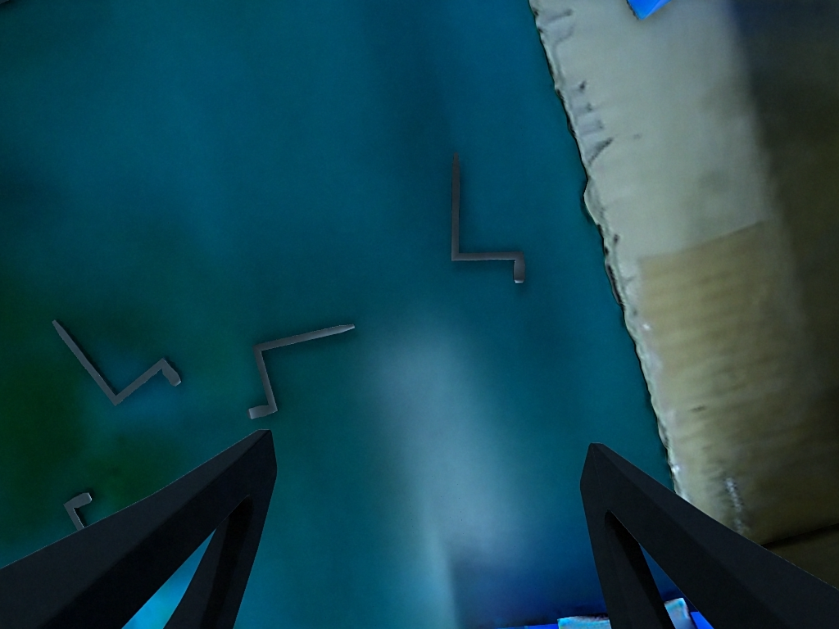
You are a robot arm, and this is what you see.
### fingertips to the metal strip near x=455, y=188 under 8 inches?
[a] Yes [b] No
[a]

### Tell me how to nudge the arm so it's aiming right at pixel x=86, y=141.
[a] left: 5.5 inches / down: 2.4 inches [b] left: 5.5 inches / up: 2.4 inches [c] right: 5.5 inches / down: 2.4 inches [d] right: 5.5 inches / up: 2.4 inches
[b]

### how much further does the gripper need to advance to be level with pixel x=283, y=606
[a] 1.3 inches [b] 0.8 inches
[a]

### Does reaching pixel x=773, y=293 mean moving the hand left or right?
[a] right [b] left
[a]

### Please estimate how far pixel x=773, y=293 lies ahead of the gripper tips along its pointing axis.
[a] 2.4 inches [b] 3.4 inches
[b]

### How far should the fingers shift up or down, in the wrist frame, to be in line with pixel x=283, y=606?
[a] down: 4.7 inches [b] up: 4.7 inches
[a]

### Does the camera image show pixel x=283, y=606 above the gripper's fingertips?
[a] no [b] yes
[a]

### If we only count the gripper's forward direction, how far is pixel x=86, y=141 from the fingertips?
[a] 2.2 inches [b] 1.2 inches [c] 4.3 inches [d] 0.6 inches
[c]

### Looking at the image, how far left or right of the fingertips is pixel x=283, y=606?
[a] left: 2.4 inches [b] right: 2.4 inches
[a]

